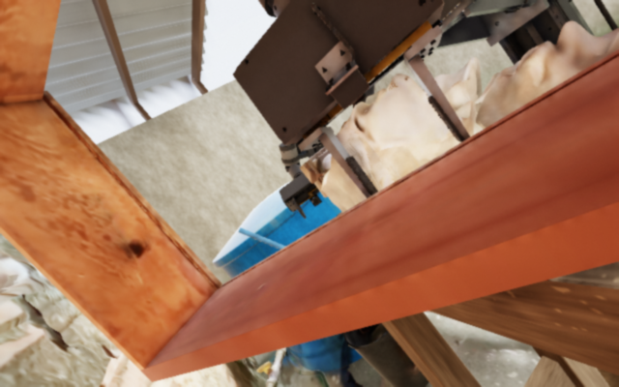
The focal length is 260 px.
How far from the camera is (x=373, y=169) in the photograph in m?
0.257

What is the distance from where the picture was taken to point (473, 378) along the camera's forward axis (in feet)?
1.253

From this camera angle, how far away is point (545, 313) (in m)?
0.112

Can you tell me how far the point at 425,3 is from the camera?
0.175m

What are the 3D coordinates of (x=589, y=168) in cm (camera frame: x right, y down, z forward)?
(8.7, -0.8, 8.0)

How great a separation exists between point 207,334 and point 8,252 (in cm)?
39.9

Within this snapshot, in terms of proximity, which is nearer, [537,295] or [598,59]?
[537,295]

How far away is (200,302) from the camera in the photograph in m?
0.318

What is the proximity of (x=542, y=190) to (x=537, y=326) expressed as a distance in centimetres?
13.9

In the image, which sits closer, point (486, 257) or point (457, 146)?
point (486, 257)

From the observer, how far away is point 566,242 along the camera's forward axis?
7.3cm

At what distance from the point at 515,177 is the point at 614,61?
0.302 ft

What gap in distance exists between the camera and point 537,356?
73.4 centimetres

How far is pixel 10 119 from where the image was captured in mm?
282

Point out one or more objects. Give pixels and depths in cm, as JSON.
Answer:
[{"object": "reddish brown wooden box", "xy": [565, 218], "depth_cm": 7.1}, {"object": "blue bar", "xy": [258, 238], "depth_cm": 104.4}]

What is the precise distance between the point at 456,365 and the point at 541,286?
366 millimetres

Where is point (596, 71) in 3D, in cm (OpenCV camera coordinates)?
(14.5, -6.2, 13.0)

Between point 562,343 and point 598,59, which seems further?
point 598,59
